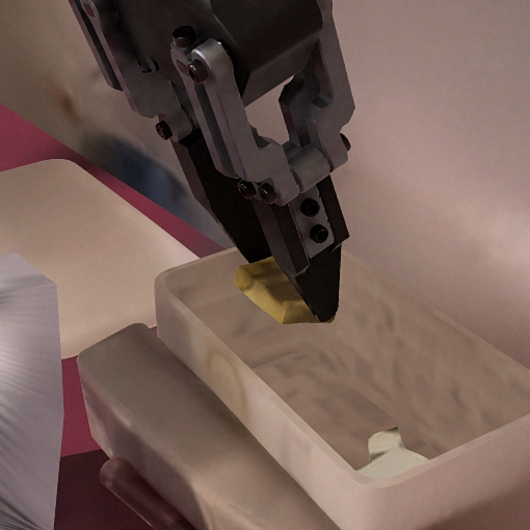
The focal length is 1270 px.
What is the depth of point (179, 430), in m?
0.397
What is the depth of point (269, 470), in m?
0.381
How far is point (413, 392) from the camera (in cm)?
43.8
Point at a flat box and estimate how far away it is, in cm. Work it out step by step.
Pixel: (180, 425)
Endpoints: (178, 512), (255, 437)
Apparent size = √((255 - 178)² + (512 - 437)²) = 107 px
Physical size ≈ 3.6 cm
Distance from the camera = focal length × physical size / apparent size = 1270 × 3.6 / 107 = 42.7 cm
